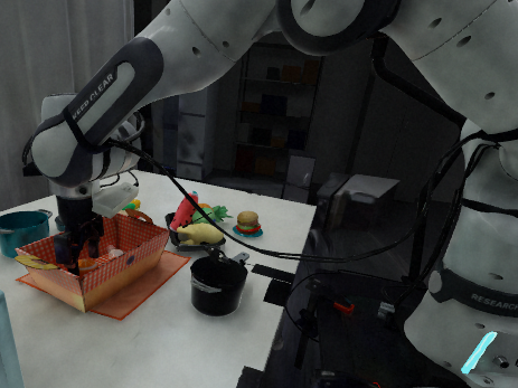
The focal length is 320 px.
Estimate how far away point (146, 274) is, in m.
0.749
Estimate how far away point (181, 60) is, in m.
0.396
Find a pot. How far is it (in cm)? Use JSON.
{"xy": [208, 280], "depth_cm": 71.4}
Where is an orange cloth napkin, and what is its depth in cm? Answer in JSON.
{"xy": [156, 280], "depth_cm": 73.2}
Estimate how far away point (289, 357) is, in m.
1.603
